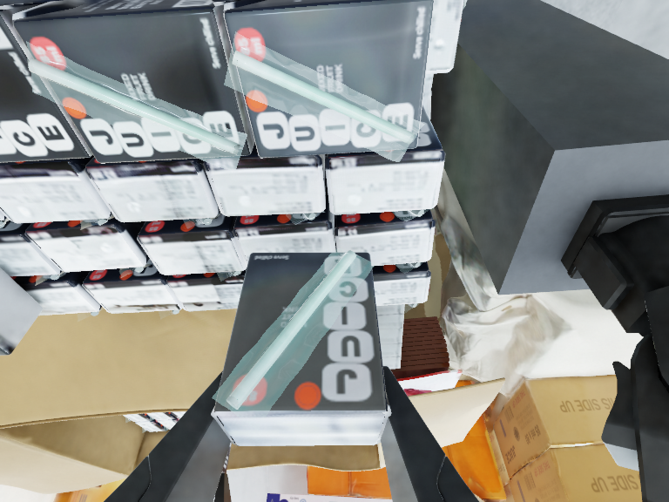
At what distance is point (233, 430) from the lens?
0.330ft

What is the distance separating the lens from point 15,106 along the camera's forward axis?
4.57 inches

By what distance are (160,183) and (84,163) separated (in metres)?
0.03

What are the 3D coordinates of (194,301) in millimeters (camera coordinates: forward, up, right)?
(211, -31, -86)

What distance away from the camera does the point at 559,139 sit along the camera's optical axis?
0.21 meters

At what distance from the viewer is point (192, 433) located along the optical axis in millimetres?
90

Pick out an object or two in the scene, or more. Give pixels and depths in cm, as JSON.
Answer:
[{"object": "juice carton", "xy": [312, 308], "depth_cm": 11.0}]

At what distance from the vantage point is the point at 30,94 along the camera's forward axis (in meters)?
0.11

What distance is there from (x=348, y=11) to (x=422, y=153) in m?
0.06

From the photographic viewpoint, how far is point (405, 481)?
0.08 m

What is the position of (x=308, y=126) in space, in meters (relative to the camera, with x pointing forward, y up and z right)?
(0.121, 0.044, -0.009)

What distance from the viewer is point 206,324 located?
0.994ft

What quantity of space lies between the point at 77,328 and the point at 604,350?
835 millimetres

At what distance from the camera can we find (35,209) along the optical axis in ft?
0.52

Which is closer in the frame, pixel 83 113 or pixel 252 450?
pixel 83 113

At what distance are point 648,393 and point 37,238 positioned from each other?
1.009 ft

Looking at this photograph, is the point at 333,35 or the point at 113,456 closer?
the point at 333,35

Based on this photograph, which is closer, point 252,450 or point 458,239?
point 252,450
